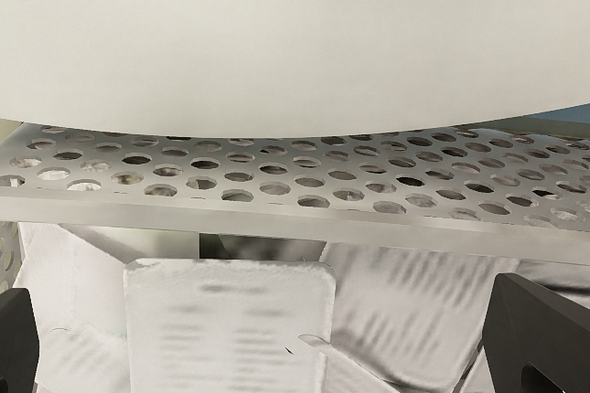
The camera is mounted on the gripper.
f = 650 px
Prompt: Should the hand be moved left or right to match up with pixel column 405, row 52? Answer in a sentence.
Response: That's right.

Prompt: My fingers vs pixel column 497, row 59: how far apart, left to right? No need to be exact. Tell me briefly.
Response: Best guess: 6 centimetres to the right.

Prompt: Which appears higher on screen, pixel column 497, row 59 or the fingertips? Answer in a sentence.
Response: In the image, pixel column 497, row 59 appears higher than the fingertips.

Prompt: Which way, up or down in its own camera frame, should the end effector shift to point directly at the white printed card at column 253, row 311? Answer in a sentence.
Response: It has to go down to point at the white printed card at column 253, row 311.

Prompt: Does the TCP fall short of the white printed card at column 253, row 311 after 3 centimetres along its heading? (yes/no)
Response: yes

